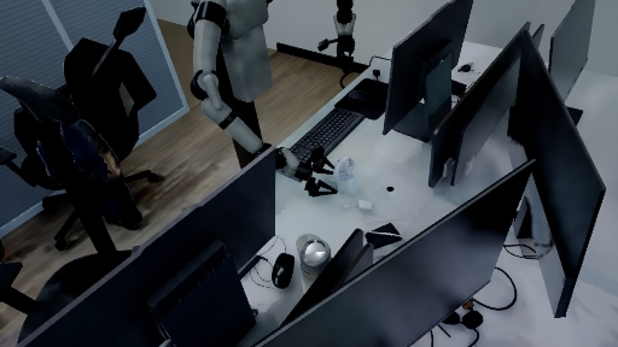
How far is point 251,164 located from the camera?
0.857 m

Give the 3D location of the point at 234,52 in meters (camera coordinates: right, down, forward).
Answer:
(-0.273, -0.447, 1.550)

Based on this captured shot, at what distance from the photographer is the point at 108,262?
1.649 metres

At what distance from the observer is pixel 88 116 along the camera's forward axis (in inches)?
77.06

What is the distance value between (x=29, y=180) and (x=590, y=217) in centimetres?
238.0

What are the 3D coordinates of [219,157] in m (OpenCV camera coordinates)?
(-0.604, -0.109, 2.826)

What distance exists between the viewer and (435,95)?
147.5 cm

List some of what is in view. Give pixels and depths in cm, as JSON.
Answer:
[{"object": "small blue fan", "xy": [348, 178], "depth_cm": 135.2}, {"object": "chair", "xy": [85, 169], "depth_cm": 145.4}, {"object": "black computer monitor", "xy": [415, 63], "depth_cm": 134.1}]

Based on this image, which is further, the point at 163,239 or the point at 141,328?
the point at 141,328

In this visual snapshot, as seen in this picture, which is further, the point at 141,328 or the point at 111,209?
the point at 111,209

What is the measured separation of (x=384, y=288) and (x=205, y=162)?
2.289 m

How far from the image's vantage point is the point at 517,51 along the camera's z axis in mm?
1611

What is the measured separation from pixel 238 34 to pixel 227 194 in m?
0.840

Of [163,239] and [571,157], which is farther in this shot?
[571,157]

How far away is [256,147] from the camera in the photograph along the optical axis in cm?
133.0

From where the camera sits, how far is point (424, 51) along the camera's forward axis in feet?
4.437

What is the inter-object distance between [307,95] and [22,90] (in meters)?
2.192

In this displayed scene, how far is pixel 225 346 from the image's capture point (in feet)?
3.285
